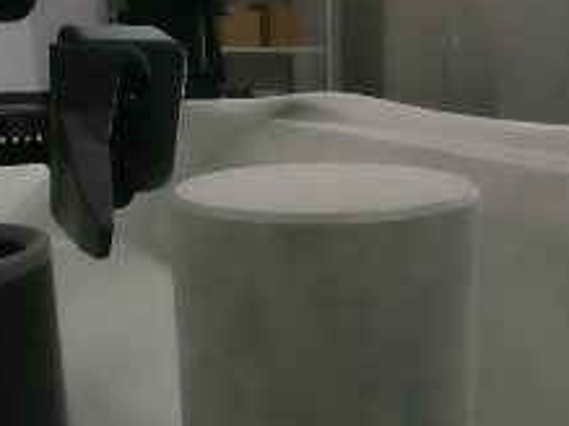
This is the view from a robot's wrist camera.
From the camera, how far is the surface at 81,222? Give it in centimetres. Digits only. -> 19
Where along the depth axis is the surface at 419,375, counting from the camera? Give it in centimetres. Digits only. -> 8
Please tell me the depth of the surface at 37,268 as seen from the camera. Give it in centimetres. Digits only. -> 15
Compared with the surface at 481,411, is the surface at 302,305 farther from the camera? True or false? -> False
I'd like the distance from the camera to the surface at 81,357. Give it in centimetres. Digits only. -> 28
